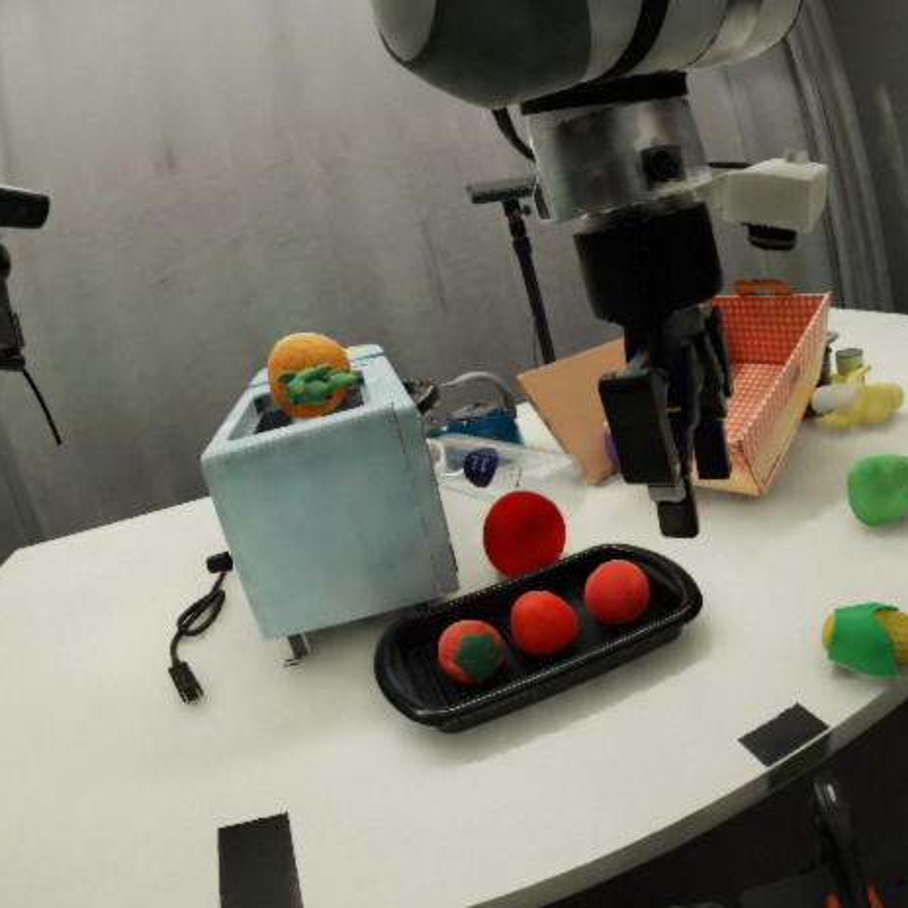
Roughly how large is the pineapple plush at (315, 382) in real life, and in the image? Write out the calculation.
Physical size ≈ 8.3 cm
Opposite edges: (277, 344), (337, 404)
Size in the image = sqrt((337 - 277)^2 + (404 - 344)^2) = 85 px
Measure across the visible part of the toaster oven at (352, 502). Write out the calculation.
Physical size ≈ 18.3 cm
Opposite edges: (217, 517), (440, 493)
Size in the image = sqrt((440 - 217)^2 + (517 - 493)^2) = 224 px
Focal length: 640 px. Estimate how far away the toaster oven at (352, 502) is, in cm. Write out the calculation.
Depth = focal length * physical size / size in the image = 640 * 18.3 / 224 = 52.3 cm
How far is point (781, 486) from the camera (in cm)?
61.3
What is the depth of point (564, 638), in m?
0.447
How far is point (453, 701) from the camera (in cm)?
43.8
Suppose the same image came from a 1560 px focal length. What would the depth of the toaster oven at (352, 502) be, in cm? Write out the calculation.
Depth = focal length * physical size / size in the image = 1560 * 18.3 / 224 = 127.4 cm
